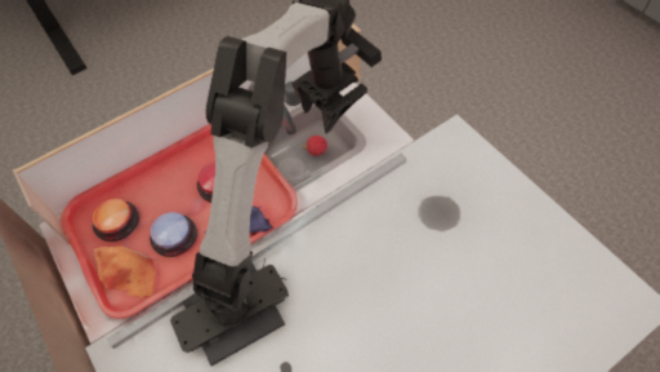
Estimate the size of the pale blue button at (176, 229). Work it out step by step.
Physical size ≈ 8.8 cm
Edges: (155, 251), (189, 217)
Size in the image = √((189 − 155)² + (251 − 217)²) = 48 px
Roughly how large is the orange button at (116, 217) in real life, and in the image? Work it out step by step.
Physical size ≈ 8.3 cm
Edges: (116, 198), (116, 241)
Size in the image = 241 − 198 = 43 px
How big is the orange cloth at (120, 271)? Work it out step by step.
Physical size ≈ 9.9 cm
Edges: (97, 271), (155, 271)
Size in the image = 155 − 97 = 58 px
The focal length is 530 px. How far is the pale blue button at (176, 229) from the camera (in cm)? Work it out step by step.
Distance from the camera = focal length × physical size / size in the image = 530 × 8.8 / 48 = 97.2 cm
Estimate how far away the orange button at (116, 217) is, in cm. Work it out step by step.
Distance from the camera = focal length × physical size / size in the image = 530 × 8.3 / 43 = 102.3 cm
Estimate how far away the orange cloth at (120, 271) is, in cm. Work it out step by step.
Distance from the camera = focal length × physical size / size in the image = 530 × 9.9 / 58 = 90.5 cm
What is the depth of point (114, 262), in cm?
97.9
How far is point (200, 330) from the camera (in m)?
0.903
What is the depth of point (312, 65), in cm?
96.8
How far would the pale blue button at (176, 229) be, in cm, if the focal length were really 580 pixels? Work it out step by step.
Distance from the camera = focal length × physical size / size in the image = 580 × 8.8 / 48 = 106.3 cm
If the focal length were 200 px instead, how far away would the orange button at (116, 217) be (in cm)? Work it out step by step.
Distance from the camera = focal length × physical size / size in the image = 200 × 8.3 / 43 = 38.6 cm
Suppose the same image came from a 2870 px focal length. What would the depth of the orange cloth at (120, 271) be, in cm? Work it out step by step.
Distance from the camera = focal length × physical size / size in the image = 2870 × 9.9 / 58 = 489.9 cm
